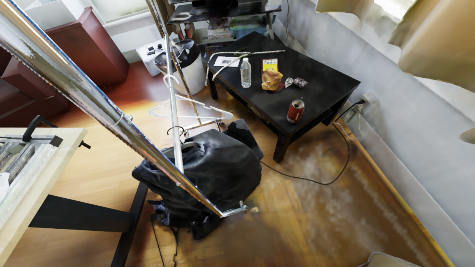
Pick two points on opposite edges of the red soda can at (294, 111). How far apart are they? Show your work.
Real size ≈ 12.8 cm
Endpoints: (290, 122), (300, 99)
Size in the image = √((300 - 290)² + (122 - 99)²) = 25 px
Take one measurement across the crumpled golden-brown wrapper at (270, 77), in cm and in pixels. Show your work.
Real size ≈ 12.1 cm
Endpoints: (266, 90), (274, 70)
Size in the image = √((274 - 266)² + (90 - 70)²) = 22 px
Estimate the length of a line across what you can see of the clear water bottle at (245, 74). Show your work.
Real size ≈ 19.4 cm
Endpoints: (245, 57), (245, 88)
Size in the image = 88 - 57 = 31 px
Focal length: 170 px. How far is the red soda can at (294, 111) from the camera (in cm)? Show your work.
Distance = focal length × real size / size in the image = 170 × 12.8 / 25 = 87.0 cm
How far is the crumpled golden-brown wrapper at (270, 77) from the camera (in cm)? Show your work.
Distance = focal length × real size / size in the image = 170 × 12.1 / 22 = 93.5 cm
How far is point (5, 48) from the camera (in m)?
0.11
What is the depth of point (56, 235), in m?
1.20
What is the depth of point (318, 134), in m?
1.26
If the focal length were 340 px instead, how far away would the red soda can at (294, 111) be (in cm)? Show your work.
Distance = focal length × real size / size in the image = 340 × 12.8 / 25 = 174.1 cm
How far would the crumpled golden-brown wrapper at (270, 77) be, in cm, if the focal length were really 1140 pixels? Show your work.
Distance = focal length × real size / size in the image = 1140 × 12.1 / 22 = 627.0 cm
